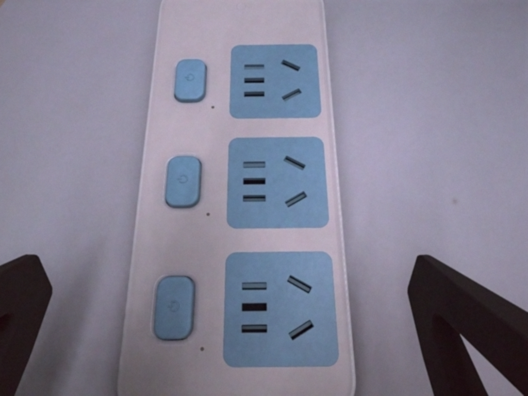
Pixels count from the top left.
To get my fingers lined up with the surface at <37, 176>, which way and how far do I move sideways? Say it as you would aloud. -> eighty-nine millimetres to the left
What's the sideways correction so the jaws line up with the surface at <132, 119>? Say it as you would aloud. -> fifty-one millimetres to the left
How much approach distance remains between the fingertips and the surface at <132, 119>? Say it as you would aloud. -> eighty-nine millimetres
fingertips to the surface at <37, 176>, forward component along the approach axis only? Say it as you would aloud. -> sixty-seven millimetres
how far forward along the gripper's pointing direction is the surface at <378, 368> relative to the finger tips
Say it as you would aloud. -> six millimetres
